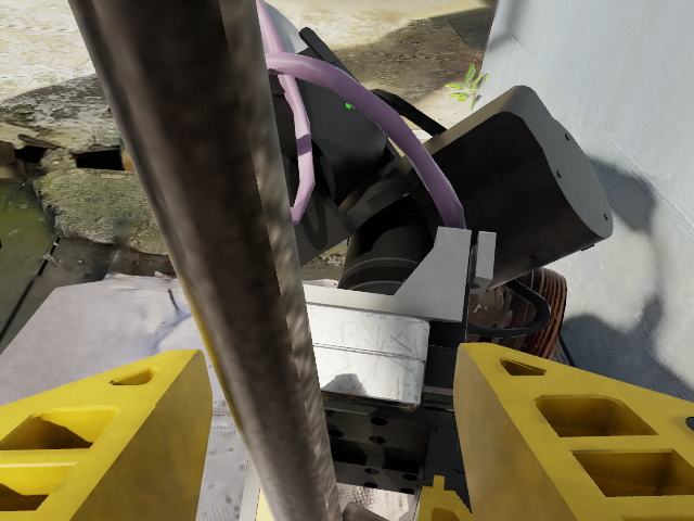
Tell me the sideways offset of the spot at pixel (367, 256) relative to the end effector.
Answer: right: 1.4 centimeters
How far does the hand need to go straight ahead to be even with the spot at pixel (345, 130)?
[a] 44.6 centimeters [b] 28.2 centimeters [c] 17.9 centimeters
Answer: c
By how much should the gripper move forward to bring its tips level with the spot at pixel (367, 256)?
[a] 69.1 centimeters [b] 7.3 centimeters [c] 32.7 centimeters [d] 15.5 centimeters
Answer: d
How far does the arm still need to advance before the fingertips are even with the spot at pixel (355, 261)?
[a] 9.6 centimeters [b] 15.8 centimeters
Answer: b
How far to the left or right of where the gripper is pointing is the spot at pixel (345, 130)?
Answer: right: 0.4 centimeters
